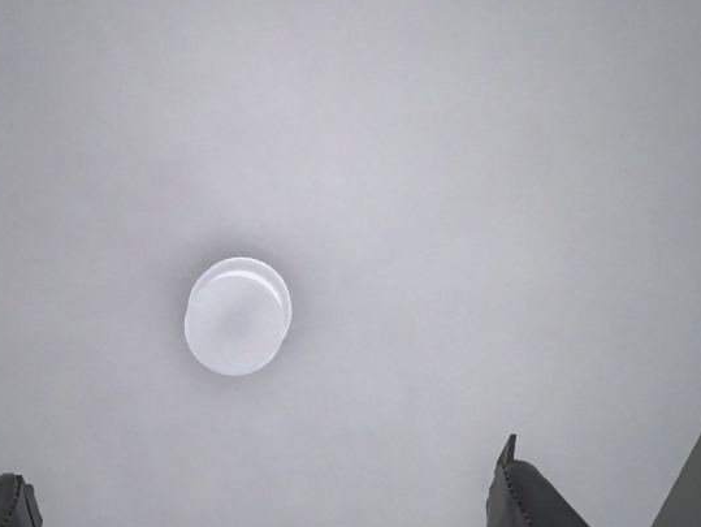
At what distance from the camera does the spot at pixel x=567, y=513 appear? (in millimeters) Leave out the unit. 86
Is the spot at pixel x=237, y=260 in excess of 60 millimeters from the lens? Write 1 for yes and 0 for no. 1
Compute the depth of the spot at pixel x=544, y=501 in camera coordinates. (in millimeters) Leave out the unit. 88
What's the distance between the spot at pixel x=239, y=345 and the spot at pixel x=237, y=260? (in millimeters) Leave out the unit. 27
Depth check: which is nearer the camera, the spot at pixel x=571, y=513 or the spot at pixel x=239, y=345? spot at pixel x=571, y=513
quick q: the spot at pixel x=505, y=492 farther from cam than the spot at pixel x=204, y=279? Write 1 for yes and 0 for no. 0
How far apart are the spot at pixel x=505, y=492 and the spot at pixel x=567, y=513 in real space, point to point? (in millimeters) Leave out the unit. 9
